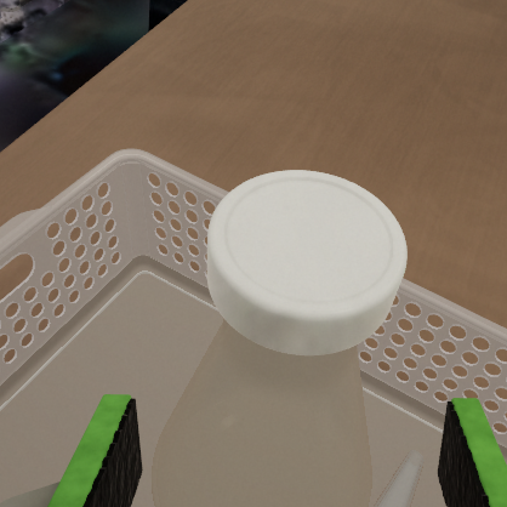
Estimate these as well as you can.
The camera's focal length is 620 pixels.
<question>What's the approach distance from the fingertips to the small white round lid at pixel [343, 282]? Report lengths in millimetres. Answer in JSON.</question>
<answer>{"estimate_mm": 14}</answer>
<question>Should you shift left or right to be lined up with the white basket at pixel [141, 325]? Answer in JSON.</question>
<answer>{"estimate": "left"}</answer>
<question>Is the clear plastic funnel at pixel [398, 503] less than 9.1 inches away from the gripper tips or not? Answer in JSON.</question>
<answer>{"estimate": true}</answer>
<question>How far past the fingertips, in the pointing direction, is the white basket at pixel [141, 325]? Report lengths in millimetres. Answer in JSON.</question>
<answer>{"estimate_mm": 170}</answer>
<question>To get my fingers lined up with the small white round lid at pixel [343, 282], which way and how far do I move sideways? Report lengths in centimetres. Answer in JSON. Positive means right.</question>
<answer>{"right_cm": 1.3}</answer>
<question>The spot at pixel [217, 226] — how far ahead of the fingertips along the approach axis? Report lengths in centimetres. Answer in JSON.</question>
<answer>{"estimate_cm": 2.6}</answer>
